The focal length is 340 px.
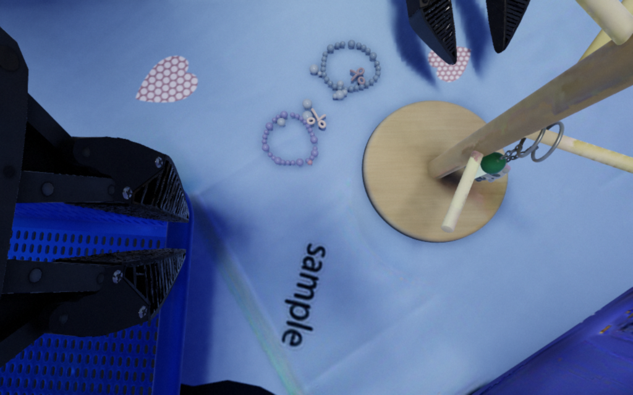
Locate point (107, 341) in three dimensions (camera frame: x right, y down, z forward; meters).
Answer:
(-0.191, 0.132, 0.309)

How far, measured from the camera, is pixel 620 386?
0.23 meters

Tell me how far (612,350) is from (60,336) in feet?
1.57

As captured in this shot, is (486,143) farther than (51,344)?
No

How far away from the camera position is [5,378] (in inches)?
11.96

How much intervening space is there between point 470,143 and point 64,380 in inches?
15.62

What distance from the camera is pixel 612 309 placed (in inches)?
12.80

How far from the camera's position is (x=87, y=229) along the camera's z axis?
1.058ft

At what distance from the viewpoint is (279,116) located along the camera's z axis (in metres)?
0.34

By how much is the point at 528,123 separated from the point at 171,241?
0.22 m

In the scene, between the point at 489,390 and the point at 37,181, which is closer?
the point at 37,181

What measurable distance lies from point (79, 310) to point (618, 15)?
0.20 metres

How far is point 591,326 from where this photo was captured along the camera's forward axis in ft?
1.05

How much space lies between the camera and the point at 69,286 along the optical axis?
0.329ft

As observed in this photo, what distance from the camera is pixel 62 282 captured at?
98 mm

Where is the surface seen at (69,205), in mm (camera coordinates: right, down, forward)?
(-200, 6, 273)

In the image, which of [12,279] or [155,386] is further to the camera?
[155,386]
